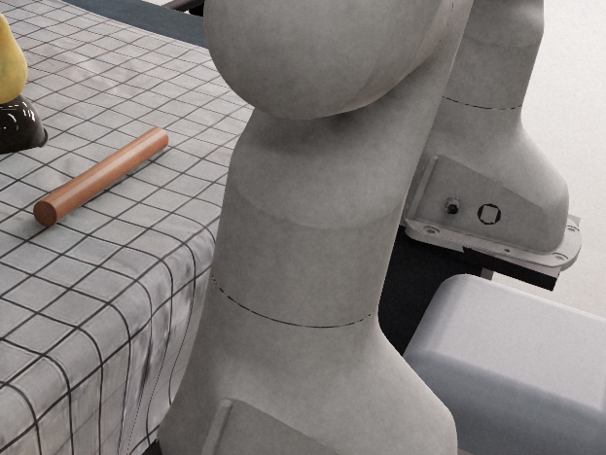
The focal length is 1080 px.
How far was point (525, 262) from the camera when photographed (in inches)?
43.29

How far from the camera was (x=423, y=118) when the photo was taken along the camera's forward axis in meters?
0.651

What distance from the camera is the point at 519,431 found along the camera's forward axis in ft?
2.856

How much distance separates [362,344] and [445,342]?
253 mm

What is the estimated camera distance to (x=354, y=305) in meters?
0.658

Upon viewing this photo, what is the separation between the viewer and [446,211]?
3.637 feet

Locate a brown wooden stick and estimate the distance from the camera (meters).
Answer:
(103,170), 1.073 meters

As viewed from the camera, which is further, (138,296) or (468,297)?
(468,297)

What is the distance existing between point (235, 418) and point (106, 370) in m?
0.230

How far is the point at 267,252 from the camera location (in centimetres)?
63.6

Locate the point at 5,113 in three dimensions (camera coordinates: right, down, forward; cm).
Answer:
(-31.2, -11.9, 111.5)

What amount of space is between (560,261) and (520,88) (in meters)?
0.179

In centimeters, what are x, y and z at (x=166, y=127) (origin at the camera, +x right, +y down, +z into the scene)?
(-16.1, -11.8, 126.9)

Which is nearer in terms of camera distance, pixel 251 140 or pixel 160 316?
pixel 251 140

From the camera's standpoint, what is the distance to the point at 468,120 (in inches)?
42.88

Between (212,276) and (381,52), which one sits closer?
(381,52)

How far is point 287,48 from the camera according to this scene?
19.82 inches

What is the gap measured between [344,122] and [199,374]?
188 millimetres
